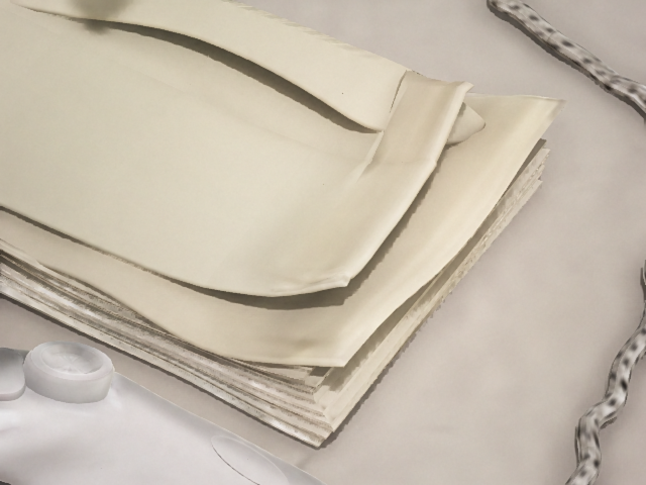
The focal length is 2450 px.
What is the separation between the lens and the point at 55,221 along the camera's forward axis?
0.701m

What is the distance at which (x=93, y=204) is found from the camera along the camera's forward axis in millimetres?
706

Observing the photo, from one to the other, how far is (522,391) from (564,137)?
0.105m

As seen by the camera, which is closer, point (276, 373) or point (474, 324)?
point (276, 373)

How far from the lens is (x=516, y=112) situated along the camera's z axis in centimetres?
72.0

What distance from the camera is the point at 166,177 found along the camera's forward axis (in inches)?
28.08

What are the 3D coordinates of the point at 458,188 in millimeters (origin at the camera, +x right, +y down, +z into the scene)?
(39, -15, 703)

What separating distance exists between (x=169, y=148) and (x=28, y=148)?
41 millimetres

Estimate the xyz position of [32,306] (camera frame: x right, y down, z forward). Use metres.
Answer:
(-0.085, 0.019, 0.721)

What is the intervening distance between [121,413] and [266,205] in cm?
14.1

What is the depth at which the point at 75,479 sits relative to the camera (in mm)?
581

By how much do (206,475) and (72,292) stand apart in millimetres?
121

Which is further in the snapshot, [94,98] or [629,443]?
[94,98]

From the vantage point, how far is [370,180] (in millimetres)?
699

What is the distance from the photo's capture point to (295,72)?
718 mm

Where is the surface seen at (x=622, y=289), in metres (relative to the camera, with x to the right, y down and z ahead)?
(0.089, 0.014, 0.725)

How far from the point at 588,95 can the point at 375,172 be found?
4.34 inches

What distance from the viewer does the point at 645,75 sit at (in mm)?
788

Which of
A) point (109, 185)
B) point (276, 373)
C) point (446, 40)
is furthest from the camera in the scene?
point (446, 40)

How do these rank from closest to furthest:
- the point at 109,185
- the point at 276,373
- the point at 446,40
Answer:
the point at 276,373, the point at 109,185, the point at 446,40

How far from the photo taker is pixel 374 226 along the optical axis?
67.0 cm

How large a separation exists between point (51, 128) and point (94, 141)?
1.4 centimetres

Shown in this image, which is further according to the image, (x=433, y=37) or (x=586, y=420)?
(x=433, y=37)
